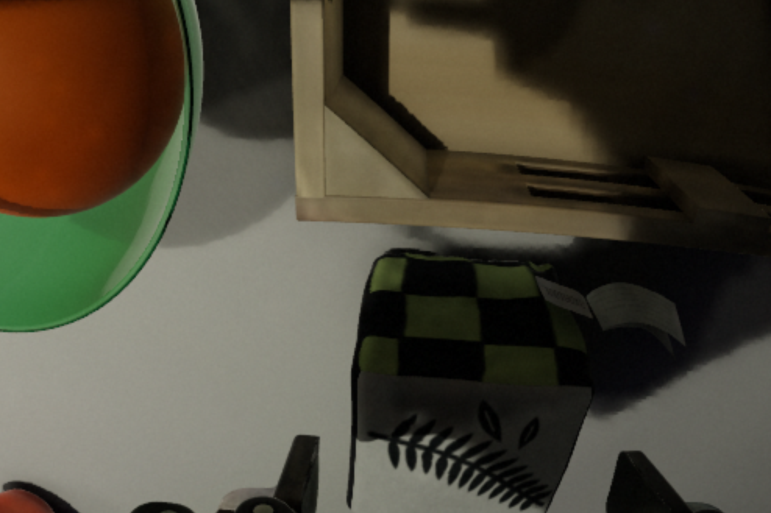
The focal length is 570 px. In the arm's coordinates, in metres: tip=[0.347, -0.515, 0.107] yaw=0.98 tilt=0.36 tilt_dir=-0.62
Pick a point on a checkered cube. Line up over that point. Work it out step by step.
Checkered cube: at (431, 381)
Going straight down, the gripper lands at: (463, 430)
Gap right in the picture ≈ -0.013 m
Gap up in the picture ≈ 0.017 m
Picture right, in the arm's axes = (cos(yaw), sin(yaw)) = (cos(0.98), sin(0.98)) = (0.557, 0.830)
Picture up, in the arm's axes = (-sin(yaw), cos(yaw)) = (-0.830, 0.557)
Move = gap right · picture right + gap up · picture up = -0.013 · (0.557, 0.830) + 0.017 · (-0.830, 0.557) = (-0.021, -0.001) m
New position = tip + move = (0.347, -0.515) + (-0.021, -0.001) = (0.326, -0.516) m
Distance to move = √((-0.021)² + (-0.001)²) = 0.021 m
Lined up before moving (within 0.02 m)? 0.021 ≥ 0.02, so no
